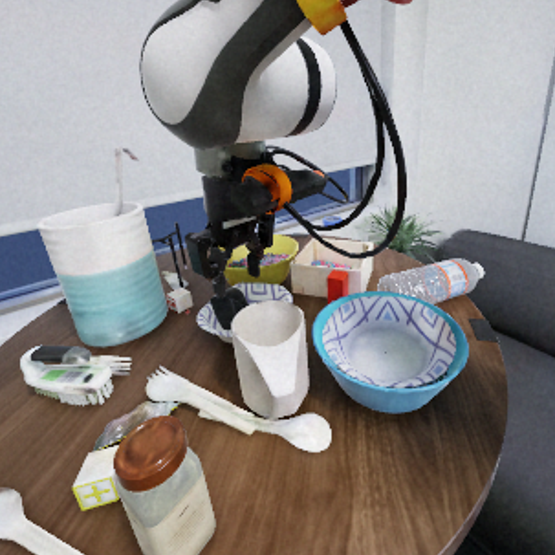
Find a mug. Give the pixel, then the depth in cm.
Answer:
(259, 334), 40.0 cm

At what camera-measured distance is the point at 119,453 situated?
0.236 metres

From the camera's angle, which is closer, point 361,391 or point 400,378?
point 361,391

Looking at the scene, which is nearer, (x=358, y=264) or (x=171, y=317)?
(x=171, y=317)

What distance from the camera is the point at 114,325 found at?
0.496 metres

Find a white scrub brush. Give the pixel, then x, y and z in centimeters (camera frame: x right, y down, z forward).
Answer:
[77,378], at (-23.5, 10.9, 42.4)

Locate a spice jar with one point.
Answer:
[176, 519]

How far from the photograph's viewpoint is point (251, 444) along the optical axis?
1.141ft

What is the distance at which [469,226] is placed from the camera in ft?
4.965

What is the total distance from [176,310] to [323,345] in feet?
0.962

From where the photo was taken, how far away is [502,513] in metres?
0.934

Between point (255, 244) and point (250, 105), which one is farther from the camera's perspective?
point (255, 244)

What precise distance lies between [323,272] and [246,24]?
41.8cm

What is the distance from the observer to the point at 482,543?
1.055 m

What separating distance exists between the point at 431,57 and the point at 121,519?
1.914 m

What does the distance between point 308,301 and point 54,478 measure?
14.70 inches

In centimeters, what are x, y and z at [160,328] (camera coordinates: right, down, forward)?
(-18.4, 6.9, 54.3)

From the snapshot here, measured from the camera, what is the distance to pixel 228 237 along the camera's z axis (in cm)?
41.9

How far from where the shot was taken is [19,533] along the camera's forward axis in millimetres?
302

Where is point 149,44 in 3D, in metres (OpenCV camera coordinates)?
(-0.089, -0.167, 0.203)
